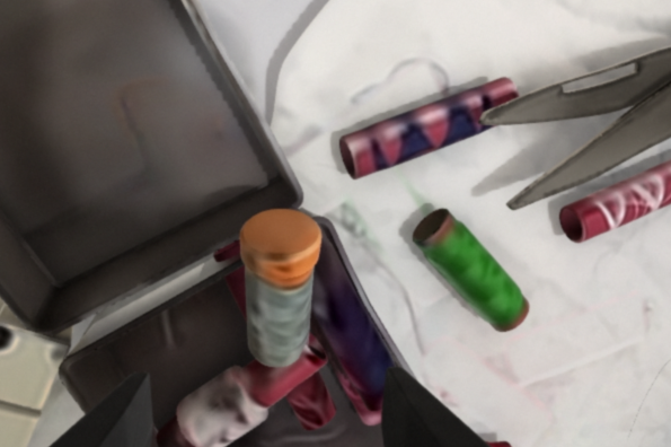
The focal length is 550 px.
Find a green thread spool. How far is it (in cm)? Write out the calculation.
Location: (474, 270)
Opposite edges: (423, 219), (520, 323)
Apparent size = √((520 − 423)² + (323 − 219)²) = 142 px
Physical size ≈ 4.9 cm
Depth = focal length × physical size / apparent size = 550 × 4.9 / 142 = 19.0 cm
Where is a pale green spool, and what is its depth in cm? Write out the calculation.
Location: (285, 250)
Opposite edges: (245, 287), (312, 287)
Apparent size = 312 − 245 = 67 px
Physical size ≈ 1.7 cm
Depth = focal length × physical size / apparent size = 550 × 1.7 / 67 = 14.0 cm
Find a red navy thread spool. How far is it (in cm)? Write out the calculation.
Location: (431, 137)
Opposite edges: (422, 105), (439, 148)
Apparent size = √((439 − 422)² + (148 − 105)²) = 46 px
Physical size ≈ 1.5 cm
Depth = focal length × physical size / apparent size = 550 × 1.5 / 46 = 17.9 cm
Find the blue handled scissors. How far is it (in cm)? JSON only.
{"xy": [663, 78], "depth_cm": 17.9}
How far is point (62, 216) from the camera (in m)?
0.156
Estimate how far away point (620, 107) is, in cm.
17.8
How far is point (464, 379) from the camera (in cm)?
21.1
